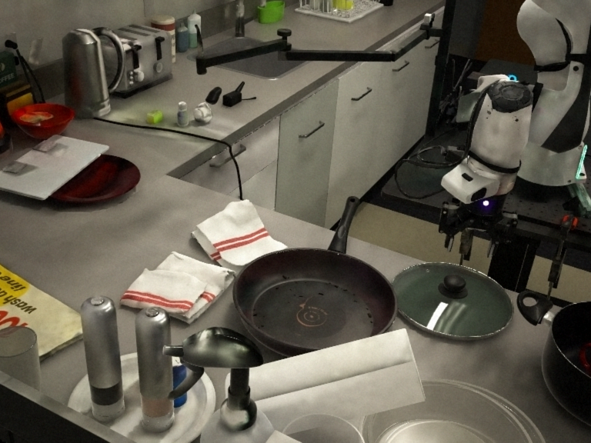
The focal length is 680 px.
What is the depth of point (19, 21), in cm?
199.7
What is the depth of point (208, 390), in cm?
111.5
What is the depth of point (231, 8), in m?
2.924
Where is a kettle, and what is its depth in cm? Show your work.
Position in the image: (91, 96)
Edge pixels: (92, 28), (96, 117)
Size in pixels = √((96 − 92)² + (117 − 28)²) = 89 px
True size ≈ 25.7 cm
Depth = focal length × true size / size in pixels = 680 × 25.7 / 89 = 196.4 cm
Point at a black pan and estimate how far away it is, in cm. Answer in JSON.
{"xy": [342, 296], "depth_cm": 138.1}
